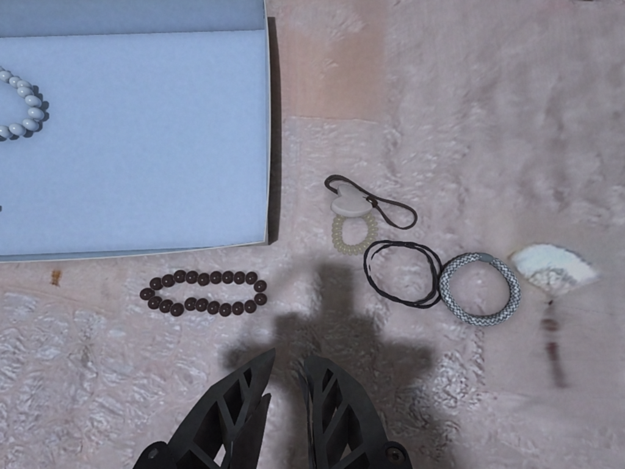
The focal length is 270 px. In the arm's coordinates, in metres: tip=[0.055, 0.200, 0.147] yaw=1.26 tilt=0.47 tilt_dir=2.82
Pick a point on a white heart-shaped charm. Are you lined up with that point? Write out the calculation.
White heart-shaped charm: pixel (343, 204)
Going straight down, the gripper lands at: (297, 338)
Gap right in the image ≈ 0.035 m
Gap up in the image ≈ 0.101 m
Image right, in the arm's axes = (cos(yaw), sin(yaw)) = (cos(1.26), sin(1.26)) = (0.306, 0.952)
Image up, in the arm's axes = (-sin(yaw), cos(yaw)) = (-0.952, 0.306)
Move = gap right * image right + gap up * image up = 0.035 * (0.306, 0.952) + 0.101 * (-0.952, 0.306) = (-0.085, 0.064) m
Target = tip + move = (0.055, 0.200) + (-0.085, 0.064) = (-0.030, 0.264) m
Distance to move = sqrt((-0.085)^2 + 0.064^2) = 0.106 m
Lined up (within 0.02 m)? 0.106 >= 0.02, so no
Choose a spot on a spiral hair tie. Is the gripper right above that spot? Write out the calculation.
Spiral hair tie: pixel (340, 221)
Going straight down, the gripper lands at: (297, 338)
Gap right in the image ≈ 0.034 m
Gap up in the image ≈ 0.091 m
Image right, in the arm's axes = (cos(yaw), sin(yaw)) = (cos(1.26), sin(1.26)) = (0.306, 0.952)
Image up, in the arm's axes = (-sin(yaw), cos(yaw)) = (-0.952, 0.306)
Move = gap right * image right + gap up * image up = 0.034 * (0.306, 0.952) + 0.091 * (-0.952, 0.306) = (-0.076, 0.060) m
Target = tip + move = (0.055, 0.200) + (-0.076, 0.060) = (-0.021, 0.260) m
Distance to move = sqrt((-0.076)^2 + 0.060^2) = 0.097 m
Lined up (within 0.02 m)? 0.097 >= 0.02, so no
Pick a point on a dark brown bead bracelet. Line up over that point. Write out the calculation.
Dark brown bead bracelet: pixel (191, 305)
Going straight down, the gripper lands at: (297, 338)
Gap right in the image ≈ -0.080 m
Gap up in the image ≈ 0.026 m
Image right, in the arm's axes = (cos(yaw), sin(yaw)) = (cos(1.26), sin(1.26)) = (0.306, 0.952)
Image up, in the arm's axes = (-sin(yaw), cos(yaw)) = (-0.952, 0.306)
Move = gap right * image right + gap up * image up = -0.080 * (0.306, 0.952) + 0.026 * (-0.952, 0.306) = (-0.049, -0.068) m
Target = tip + move = (0.055, 0.200) + (-0.049, -0.068) = (0.006, 0.132) m
Distance to move = sqrt((-0.049)^2 + (-0.068)^2) = 0.084 m
Lined up already (within 0.02 m)? 0.084 >= 0.02, so no
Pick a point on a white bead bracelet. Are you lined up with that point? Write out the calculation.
White bead bracelet: pixel (33, 101)
Going straight down, the gripper lands at: (297, 338)
Gap right in the image ≈ -0.225 m
Gap up in the image ≈ 0.193 m
Image right, in the arm's axes = (cos(yaw), sin(yaw)) = (cos(1.26), sin(1.26)) = (0.306, 0.952)
Image up, in the arm's axes = (-sin(yaw), cos(yaw)) = (-0.952, 0.306)
Move = gap right * image right + gap up * image up = -0.225 * (0.306, 0.952) + 0.193 * (-0.952, 0.306) = (-0.253, -0.155) m
Target = tip + move = (0.055, 0.200) + (-0.253, -0.155) = (-0.198, 0.045) m
Distance to move = sqrt((-0.253)^2 + (-0.155)^2) = 0.297 m
Lined up (within 0.02 m)? 0.297 >= 0.02, so no
